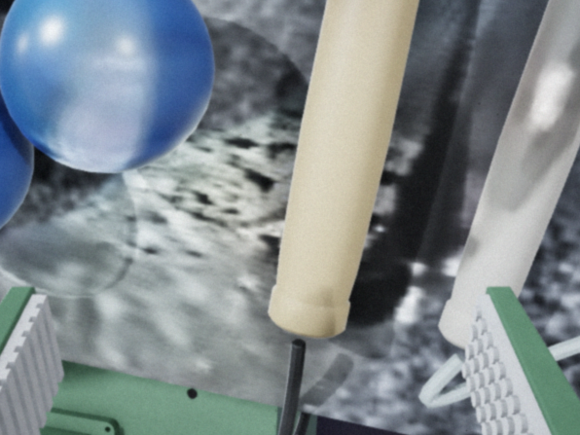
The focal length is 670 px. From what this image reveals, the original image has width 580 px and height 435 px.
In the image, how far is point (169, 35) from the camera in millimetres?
185

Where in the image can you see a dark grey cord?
(295, 384)

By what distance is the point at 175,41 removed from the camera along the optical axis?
0.186m

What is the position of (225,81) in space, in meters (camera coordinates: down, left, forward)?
(-0.047, 0.022, 0.232)

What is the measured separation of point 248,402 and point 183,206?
0.510m

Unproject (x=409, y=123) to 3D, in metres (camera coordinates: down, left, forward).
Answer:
(-0.031, -0.039, 0.219)

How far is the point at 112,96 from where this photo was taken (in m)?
0.181

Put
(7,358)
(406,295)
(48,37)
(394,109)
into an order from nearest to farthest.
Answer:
(7,358)
(48,37)
(394,109)
(406,295)

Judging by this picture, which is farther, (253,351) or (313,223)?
(253,351)

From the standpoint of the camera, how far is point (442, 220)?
0.221 metres

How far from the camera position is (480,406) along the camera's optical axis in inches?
5.34

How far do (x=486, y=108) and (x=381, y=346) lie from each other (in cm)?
8.6

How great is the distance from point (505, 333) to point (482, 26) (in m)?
0.119

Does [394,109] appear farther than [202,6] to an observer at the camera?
No

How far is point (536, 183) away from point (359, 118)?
53 mm

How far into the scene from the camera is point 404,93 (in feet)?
0.717

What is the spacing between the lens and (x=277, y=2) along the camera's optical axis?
224 millimetres

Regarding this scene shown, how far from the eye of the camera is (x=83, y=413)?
0.759m
